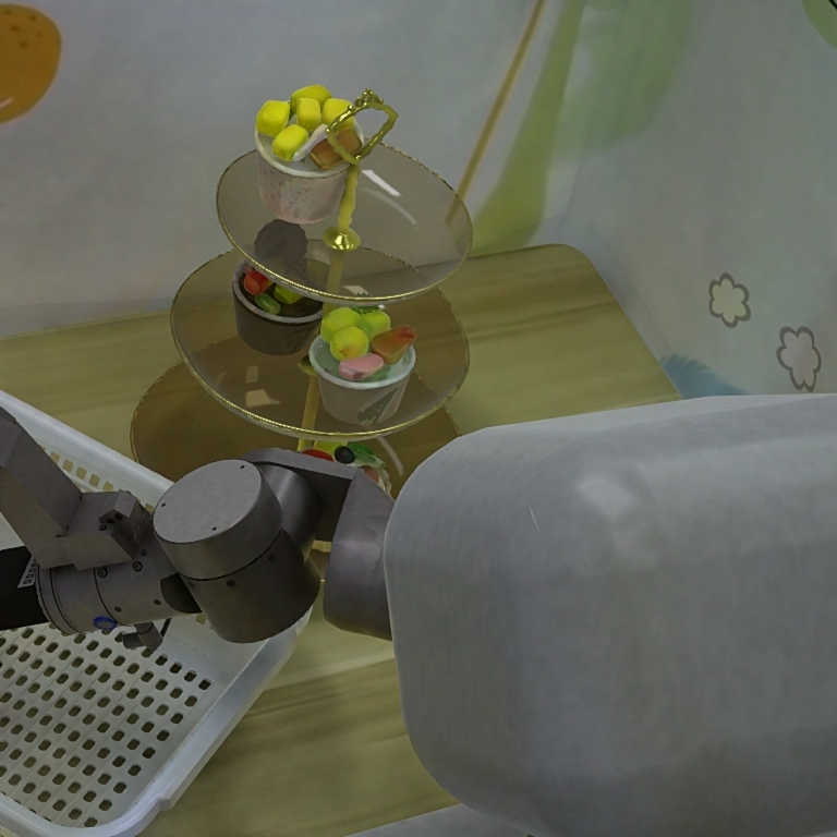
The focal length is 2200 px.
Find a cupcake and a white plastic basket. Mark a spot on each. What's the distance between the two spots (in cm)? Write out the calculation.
Cupcake: pixel (355, 374), depth ≈ 137.3 cm
White plastic basket: pixel (195, 655), depth ≈ 138.1 cm
Difference in the image plane ≈ 20.3 cm
Depth difference = 138.1 − 137.3 = 0.8 cm
Total distance = √(difference in the image plane² + depth difference²) = √(20.3² + 0.8²) = 20.3 cm
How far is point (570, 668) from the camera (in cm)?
55.7
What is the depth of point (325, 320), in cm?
138.9
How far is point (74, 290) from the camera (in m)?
1.599
